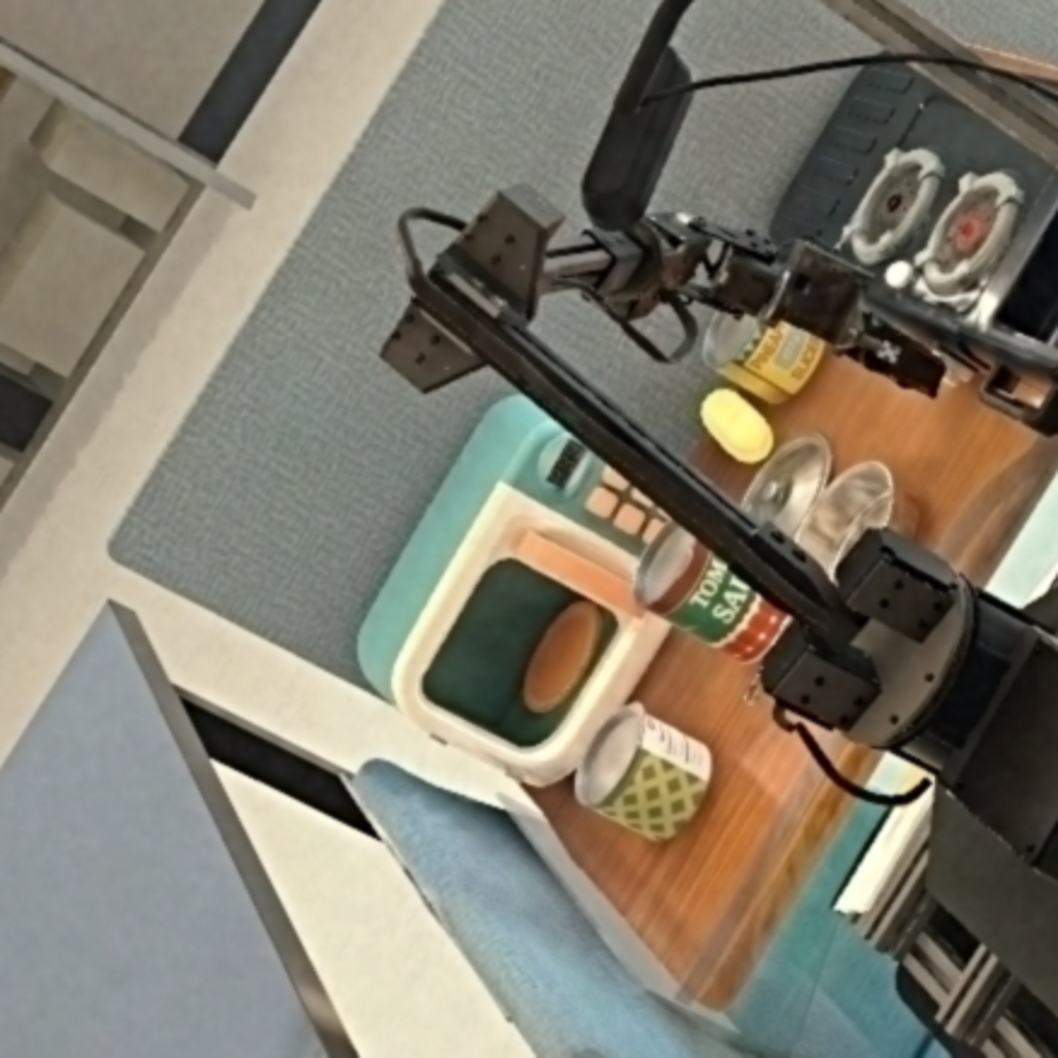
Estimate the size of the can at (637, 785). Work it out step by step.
Actual size ≈ 6.5 cm
Endpoints: (619, 823), (668, 725)
Size in pixels = √((668 − 619)² + (823 − 725)²) = 110 px
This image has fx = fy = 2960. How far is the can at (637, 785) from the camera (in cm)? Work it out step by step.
Distance from the camera = focal length × actual size / size in pixels = 2960 × 6.5 / 110 = 174.9 cm
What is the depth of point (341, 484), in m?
1.946
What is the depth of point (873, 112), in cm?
197.6
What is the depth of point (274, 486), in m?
1.928
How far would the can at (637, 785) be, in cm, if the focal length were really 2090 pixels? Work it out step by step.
Distance from the camera = focal length × actual size / size in pixels = 2090 × 6.5 / 110 = 123.5 cm
